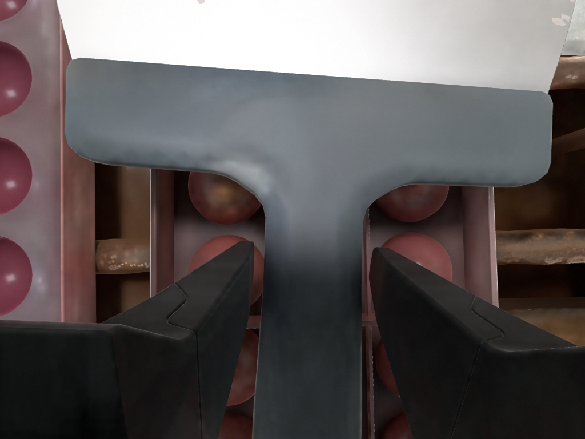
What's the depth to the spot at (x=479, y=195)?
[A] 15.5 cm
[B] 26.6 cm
A

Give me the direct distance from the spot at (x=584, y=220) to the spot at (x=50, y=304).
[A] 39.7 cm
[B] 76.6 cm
A

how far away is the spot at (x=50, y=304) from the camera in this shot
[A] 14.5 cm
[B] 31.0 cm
A

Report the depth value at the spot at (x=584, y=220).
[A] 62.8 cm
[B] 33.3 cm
B

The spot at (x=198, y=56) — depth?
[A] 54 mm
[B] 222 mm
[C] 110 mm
C

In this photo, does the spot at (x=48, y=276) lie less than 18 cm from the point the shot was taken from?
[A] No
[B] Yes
B

